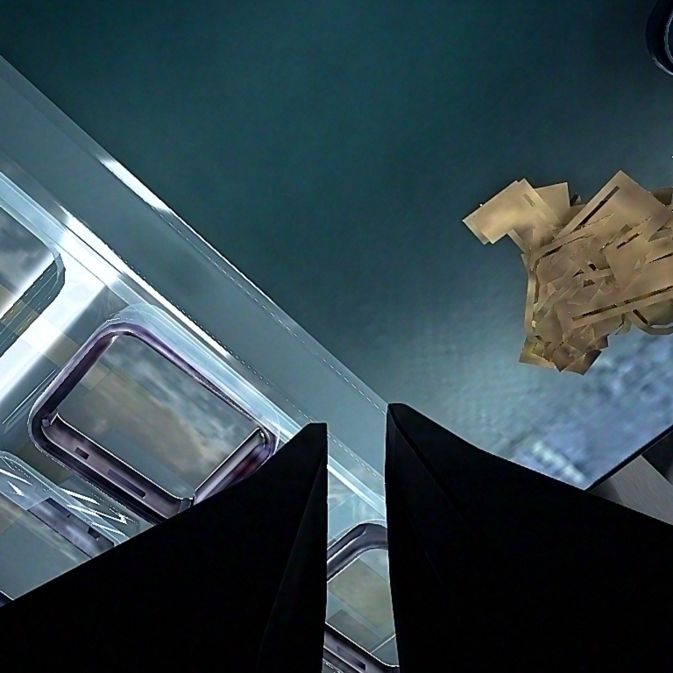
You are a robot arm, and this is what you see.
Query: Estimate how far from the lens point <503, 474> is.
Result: 7.4 centimetres.
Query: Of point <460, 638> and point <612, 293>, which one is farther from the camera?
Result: Point <612, 293>.
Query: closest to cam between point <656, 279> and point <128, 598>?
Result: Point <128, 598>.
